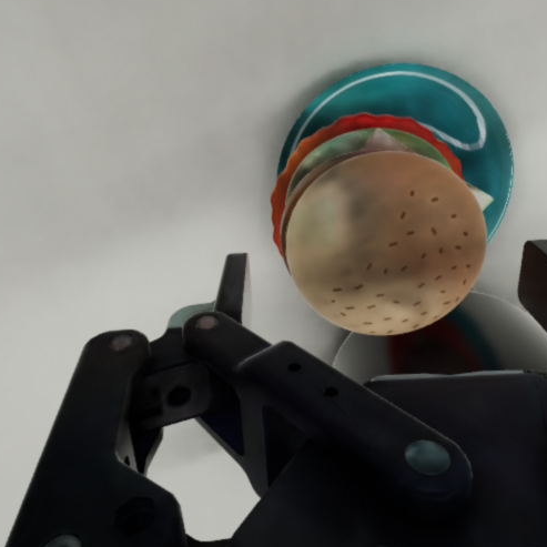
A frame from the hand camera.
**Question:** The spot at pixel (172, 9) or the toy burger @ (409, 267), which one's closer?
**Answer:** The toy burger @ (409, 267).

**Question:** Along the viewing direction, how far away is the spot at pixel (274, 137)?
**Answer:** 21.3 centimetres.

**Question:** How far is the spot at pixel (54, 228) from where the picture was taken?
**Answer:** 23.4 centimetres.

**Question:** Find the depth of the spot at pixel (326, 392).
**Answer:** 8.7 centimetres.

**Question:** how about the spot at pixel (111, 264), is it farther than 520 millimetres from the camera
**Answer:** Nope.

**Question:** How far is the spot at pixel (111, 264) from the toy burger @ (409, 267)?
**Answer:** 14.7 centimetres.

